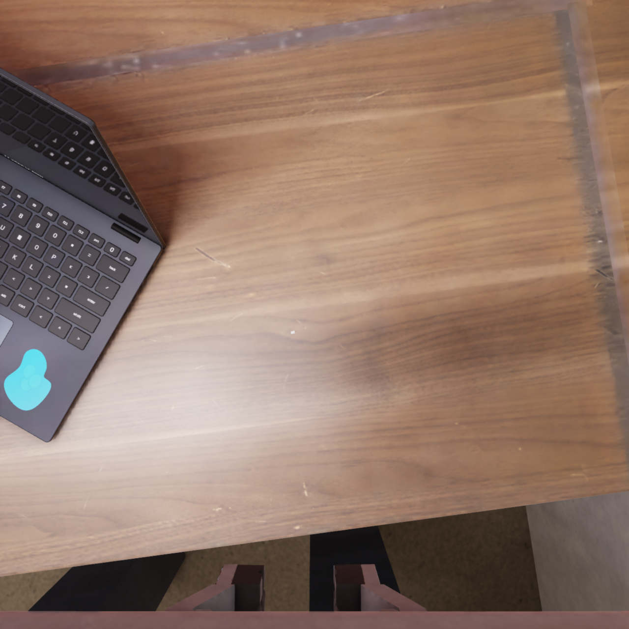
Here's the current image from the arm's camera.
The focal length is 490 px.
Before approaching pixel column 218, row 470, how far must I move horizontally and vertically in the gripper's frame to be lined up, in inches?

3.4 in to the left / 1.5 in down

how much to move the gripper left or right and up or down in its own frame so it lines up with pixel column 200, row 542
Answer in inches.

4.0 in to the left / 4.2 in down

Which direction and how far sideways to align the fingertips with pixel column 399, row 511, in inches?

3.4 in to the right

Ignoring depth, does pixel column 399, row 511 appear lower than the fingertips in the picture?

no

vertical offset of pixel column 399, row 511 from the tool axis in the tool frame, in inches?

3.1 in down

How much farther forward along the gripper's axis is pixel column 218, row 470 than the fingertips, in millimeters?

about 294 mm

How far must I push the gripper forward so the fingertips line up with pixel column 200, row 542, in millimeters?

about 295 mm

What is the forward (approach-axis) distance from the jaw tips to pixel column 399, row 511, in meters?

about 0.296 m

